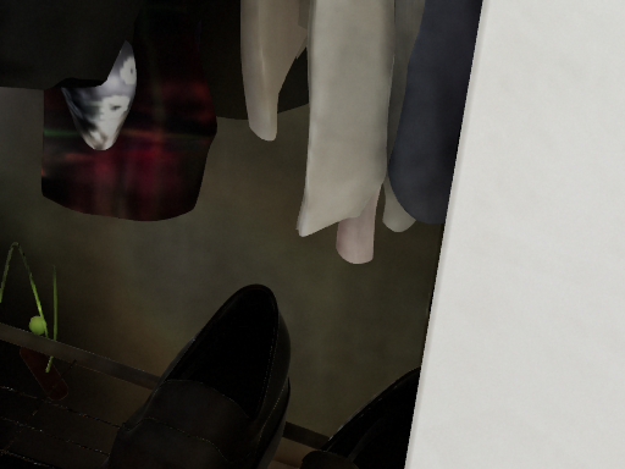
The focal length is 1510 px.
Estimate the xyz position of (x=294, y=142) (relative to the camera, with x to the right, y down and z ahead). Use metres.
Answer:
(-0.015, -0.079, 1.291)

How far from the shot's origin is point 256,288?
1.100m

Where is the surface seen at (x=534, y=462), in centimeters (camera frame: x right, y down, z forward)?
(6.2, 6.4, 42.5)

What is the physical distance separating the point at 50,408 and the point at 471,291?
1.256 m

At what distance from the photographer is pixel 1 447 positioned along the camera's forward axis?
1667 millimetres

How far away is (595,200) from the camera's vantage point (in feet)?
1.211

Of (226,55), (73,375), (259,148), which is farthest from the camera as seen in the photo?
(73,375)

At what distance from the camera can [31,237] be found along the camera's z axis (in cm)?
146.8

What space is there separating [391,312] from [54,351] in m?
0.334

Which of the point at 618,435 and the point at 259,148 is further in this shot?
the point at 259,148

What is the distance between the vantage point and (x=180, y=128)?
2.548 ft

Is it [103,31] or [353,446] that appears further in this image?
[353,446]

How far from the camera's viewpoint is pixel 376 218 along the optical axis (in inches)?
51.42

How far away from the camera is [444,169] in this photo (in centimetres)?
70.3

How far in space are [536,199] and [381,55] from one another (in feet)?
1.051

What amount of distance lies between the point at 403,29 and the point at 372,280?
67.0cm

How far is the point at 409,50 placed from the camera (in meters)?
0.695
